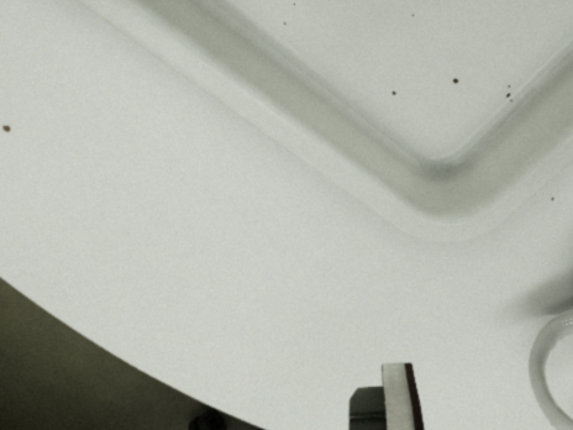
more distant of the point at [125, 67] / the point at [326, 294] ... The point at [326, 294].
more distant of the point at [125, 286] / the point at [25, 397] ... The point at [25, 397].
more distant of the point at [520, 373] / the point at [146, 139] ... The point at [520, 373].
